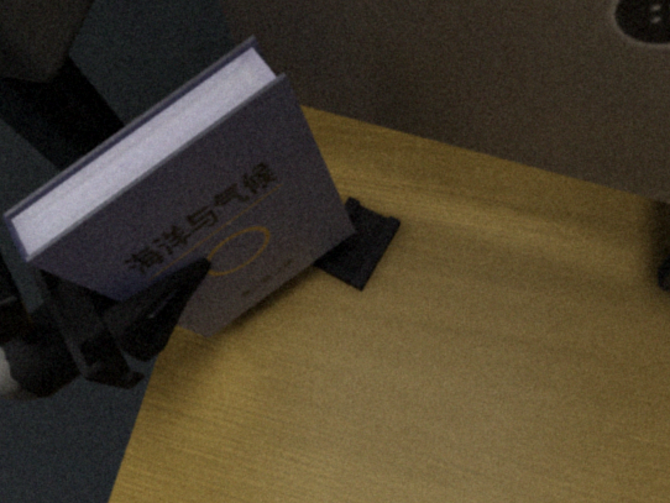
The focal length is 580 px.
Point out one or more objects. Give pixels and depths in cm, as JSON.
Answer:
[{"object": "thick hardcover book", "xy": [174, 183], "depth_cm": 31.5}]

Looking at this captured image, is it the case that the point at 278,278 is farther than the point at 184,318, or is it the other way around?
the point at 278,278

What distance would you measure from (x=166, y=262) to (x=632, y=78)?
298mm

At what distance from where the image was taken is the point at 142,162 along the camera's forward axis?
0.997 feet

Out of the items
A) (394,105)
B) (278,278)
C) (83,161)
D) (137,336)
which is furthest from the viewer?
(278,278)

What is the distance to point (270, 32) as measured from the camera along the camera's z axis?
1.327 ft

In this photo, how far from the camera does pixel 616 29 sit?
0.296 metres

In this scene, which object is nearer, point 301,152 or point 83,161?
point 83,161

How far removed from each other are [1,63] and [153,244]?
1.372ft

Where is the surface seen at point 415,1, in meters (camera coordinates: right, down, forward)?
(0.046, -0.142, 0.328)

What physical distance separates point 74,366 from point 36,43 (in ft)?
1.277

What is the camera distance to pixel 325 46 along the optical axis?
1.298ft

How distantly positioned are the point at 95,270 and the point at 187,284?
8.3 cm

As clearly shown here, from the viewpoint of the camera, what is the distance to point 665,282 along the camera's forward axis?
0.524 meters

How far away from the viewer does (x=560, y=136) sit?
39.4cm

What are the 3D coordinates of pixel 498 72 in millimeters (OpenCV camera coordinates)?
(100, -110, 357)

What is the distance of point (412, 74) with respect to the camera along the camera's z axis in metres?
0.390

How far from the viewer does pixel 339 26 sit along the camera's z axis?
1.218 feet
